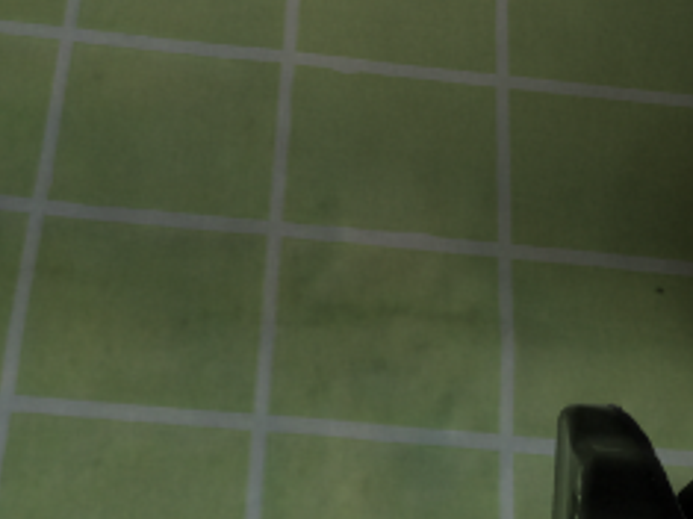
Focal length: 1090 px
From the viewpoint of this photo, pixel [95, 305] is 21.1 cm away.
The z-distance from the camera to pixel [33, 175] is 21.9 cm.
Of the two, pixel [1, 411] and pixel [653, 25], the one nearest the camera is pixel [1, 411].
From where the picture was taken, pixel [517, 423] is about 21.4 cm away.
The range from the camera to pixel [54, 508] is 20.0 cm.
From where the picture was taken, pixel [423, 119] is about 23.4 cm away.
